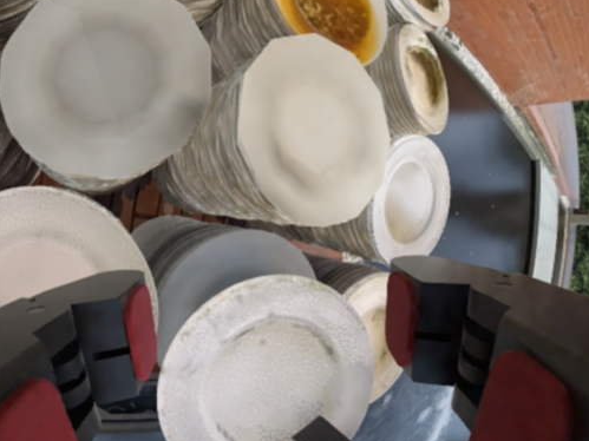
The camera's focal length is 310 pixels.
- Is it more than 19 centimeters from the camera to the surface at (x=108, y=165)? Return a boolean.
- True
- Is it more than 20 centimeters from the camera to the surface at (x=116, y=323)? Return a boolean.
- False
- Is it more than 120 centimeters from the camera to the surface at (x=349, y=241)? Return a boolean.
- False
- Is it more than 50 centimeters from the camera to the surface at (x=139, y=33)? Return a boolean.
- False
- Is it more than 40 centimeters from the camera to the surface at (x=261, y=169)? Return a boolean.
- False
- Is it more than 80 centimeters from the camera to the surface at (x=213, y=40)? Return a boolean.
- False
